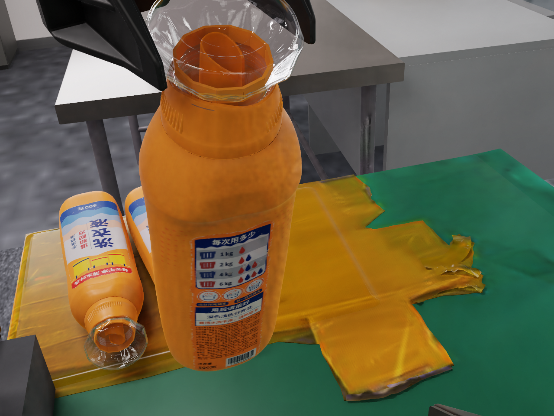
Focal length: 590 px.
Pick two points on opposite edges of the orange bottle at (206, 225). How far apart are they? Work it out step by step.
Physical span: about 8.0 cm
Edges: (148, 223), (290, 229)
Span in the image = sqrt((290 - 148)^2 + (229 - 223)^2) = 142 px
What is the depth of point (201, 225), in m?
0.291
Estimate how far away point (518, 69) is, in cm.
161.6
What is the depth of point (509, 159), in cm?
99.6
